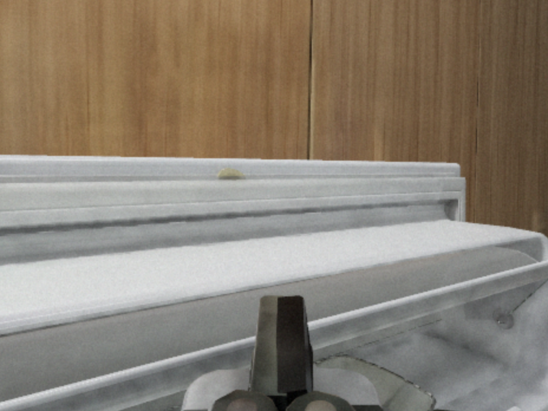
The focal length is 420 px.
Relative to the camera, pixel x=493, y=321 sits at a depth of 35 cm.
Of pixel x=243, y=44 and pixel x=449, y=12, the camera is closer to pixel x=243, y=44.
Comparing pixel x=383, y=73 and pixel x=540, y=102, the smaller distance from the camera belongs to pixel x=383, y=73.
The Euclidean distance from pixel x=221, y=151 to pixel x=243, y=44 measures 12 cm.
